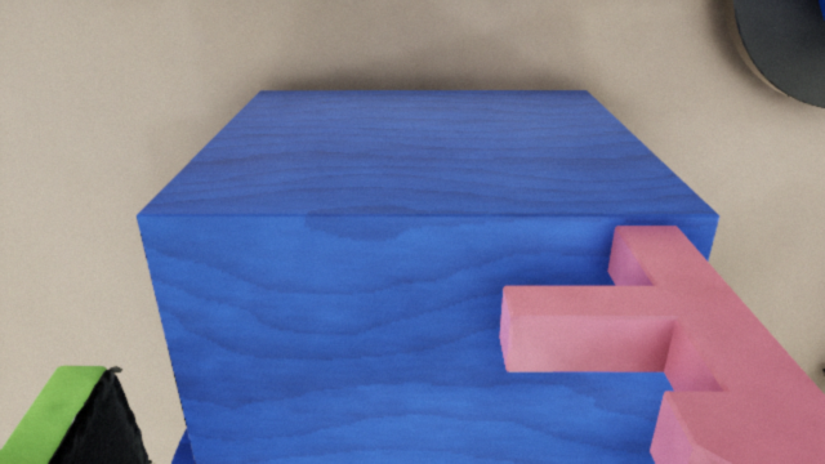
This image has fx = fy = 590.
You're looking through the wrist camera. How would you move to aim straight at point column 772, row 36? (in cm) 7.2 cm to the right and 5.1 cm up in the gripper frame.
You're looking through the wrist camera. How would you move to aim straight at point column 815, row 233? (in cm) 10.1 cm to the right and 0.2 cm up in the gripper frame.
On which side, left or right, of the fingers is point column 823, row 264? The answer is right.
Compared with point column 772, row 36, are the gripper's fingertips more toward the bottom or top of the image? The gripper's fingertips are nearer the bottom of the image than point column 772, row 36.
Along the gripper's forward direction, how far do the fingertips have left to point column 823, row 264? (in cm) Approx. 5.4 cm.
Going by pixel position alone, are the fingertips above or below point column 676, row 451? In the camera image, the fingertips are above point column 676, row 451.
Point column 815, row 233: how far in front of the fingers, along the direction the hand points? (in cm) 5.4 cm forward.
